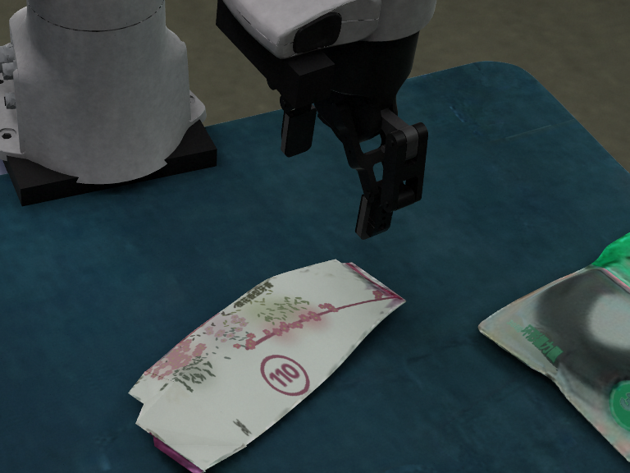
(1) Report the depth value at the surface at column 27, row 435. (Unit: meters)
Solution: Approx. 1.049 m.
(2) distance from camera to the surface at column 100, row 36, in meters?
Solution: Approx. 1.166 m.
(3) Distance, the surface at column 24, row 121 to the surface at column 176, row 386, in meters?
Solution: Approx. 0.307 m.
(4) Depth of the surface at column 24, row 121 from the viewer, in meters?
Solution: Approx. 1.231 m.
(5) how far away is the surface at column 176, row 386 from the camera in this shot
(Unit: meters)
Solution: Approx. 1.047 m.
(6) Estimate depth: the surface at column 345, row 359. (Unit: meters)
Solution: Approx. 1.108 m.
